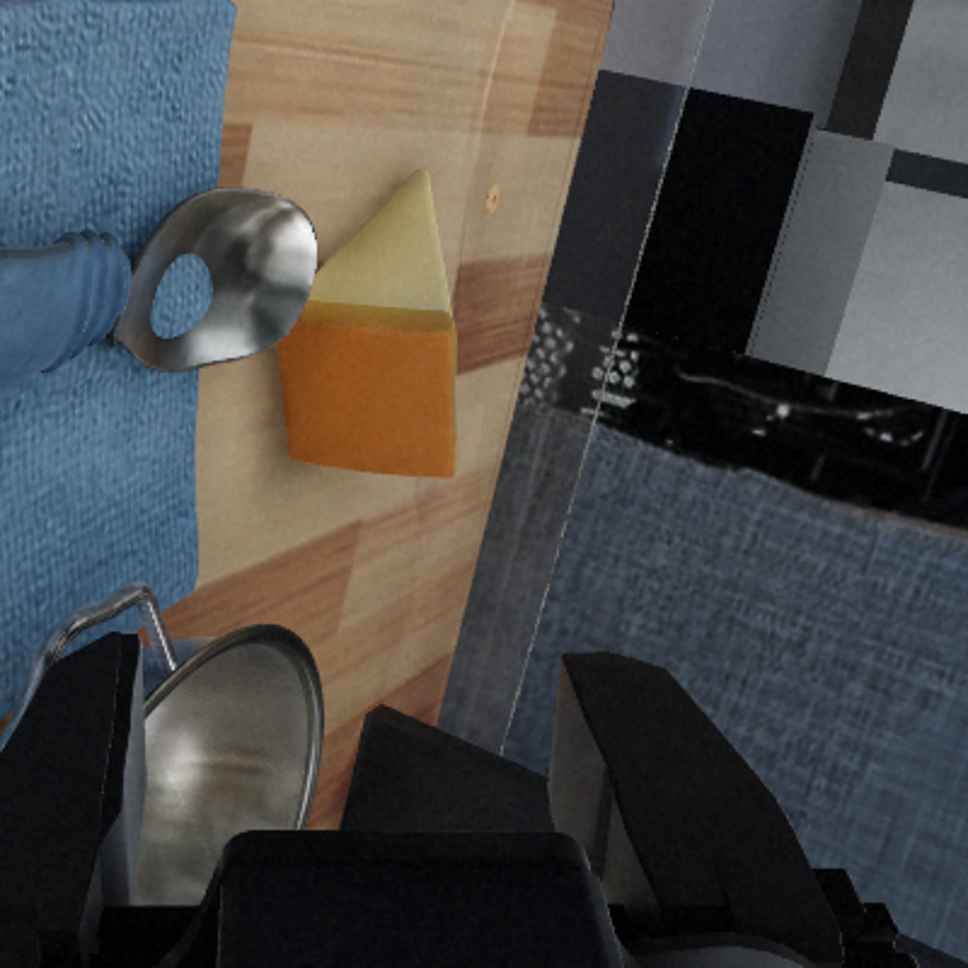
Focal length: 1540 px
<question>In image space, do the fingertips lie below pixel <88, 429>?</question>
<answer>yes</answer>
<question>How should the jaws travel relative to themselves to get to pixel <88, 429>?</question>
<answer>1.5 inches to the left, 0.4 inches up, 2.4 inches forward</answer>
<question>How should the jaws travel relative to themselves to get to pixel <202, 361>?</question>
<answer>0.9 inches to the left, 0.5 inches up, 3.2 inches forward</answer>
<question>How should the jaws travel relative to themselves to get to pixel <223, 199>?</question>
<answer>0.7 inches to the left, 1.6 inches up, 3.2 inches forward</answer>
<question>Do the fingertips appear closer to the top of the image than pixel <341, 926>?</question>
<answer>yes</answer>
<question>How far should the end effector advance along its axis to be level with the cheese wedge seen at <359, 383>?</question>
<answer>4.6 inches</answer>
